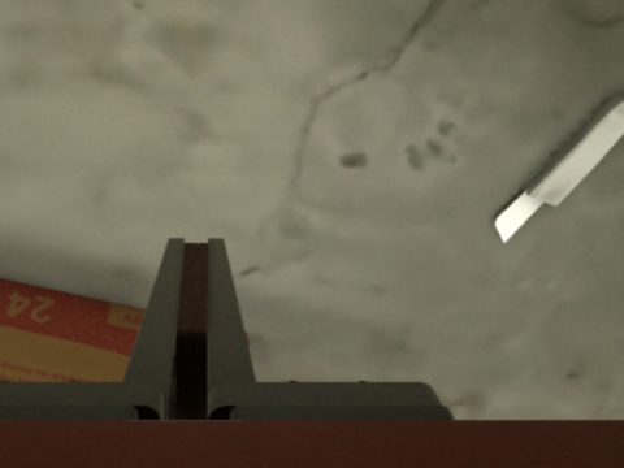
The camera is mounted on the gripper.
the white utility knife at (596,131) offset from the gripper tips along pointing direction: 344 millimeters.
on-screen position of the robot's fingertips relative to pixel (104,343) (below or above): Above.
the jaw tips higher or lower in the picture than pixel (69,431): Higher.
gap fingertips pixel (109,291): 449 millimeters.
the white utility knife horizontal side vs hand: Right.
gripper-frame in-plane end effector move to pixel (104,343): 67 millimeters to the left; 167 millimeters down.
